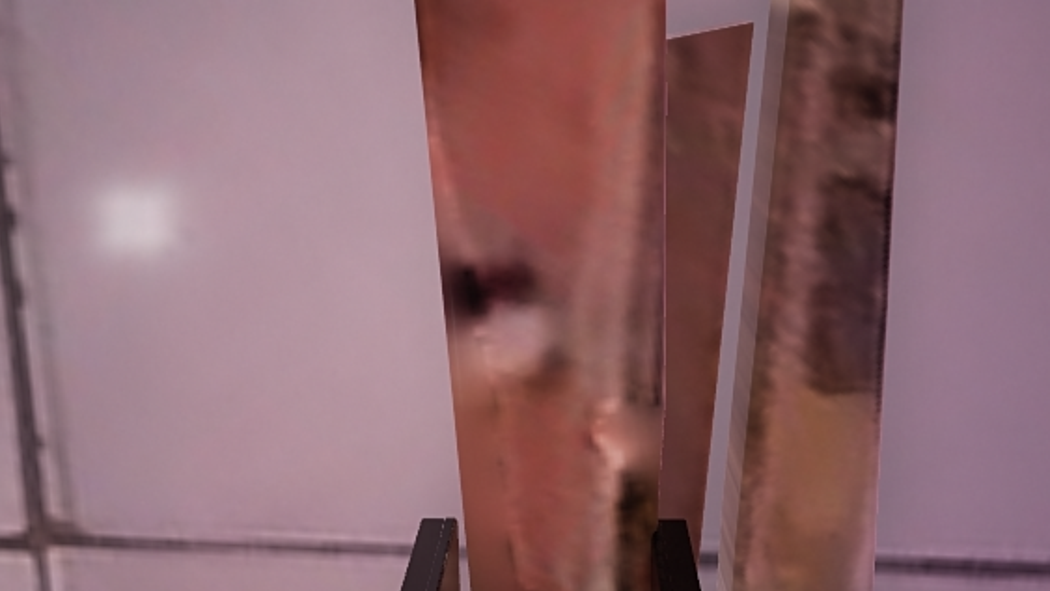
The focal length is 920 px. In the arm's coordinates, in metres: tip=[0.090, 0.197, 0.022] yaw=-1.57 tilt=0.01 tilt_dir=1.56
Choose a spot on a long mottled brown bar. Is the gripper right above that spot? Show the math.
Long mottled brown bar: at (806, 112)
Going straight down, the gripper lands at: (556, 488)
Gap right in the image ≈ 0.049 m
Gap up in the image ≈ 0.085 m
Image right, in the arm's axes = (cos(yaw), sin(yaw)) = (cos(-1.57), sin(-1.57)) = (0.001, -1.000)
Image up, in the arm's axes = (-sin(yaw), cos(yaw)) = (1.000, 0.001)
Move = gap right * image right + gap up * image up = 0.049 * (0.001, -1.000) + 0.085 * (1.000, 0.001) = (0.085, -0.049) m
New position = tip + move = (0.090, 0.197) + (0.085, -0.049) = (0.175, 0.148) m
Length of the move = sqrt(0.085^2 + (-0.049)^2) = 0.098 m
Lined up (within 0.02 m)? 0.098 >= 0.02, so no
